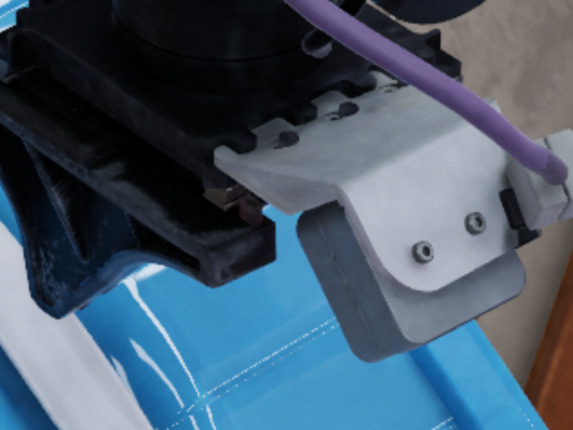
The depth of the point at (495, 323) is 2.07 metres.
The point at (495, 323) and the point at (124, 106) sit about 0.46 metres from each other.
The distance separating the point at (124, 253) and the point at (184, 387) is roughly 0.15 metres.
The distance between the camera and the point at (184, 387) comes out to 1.80 metres.
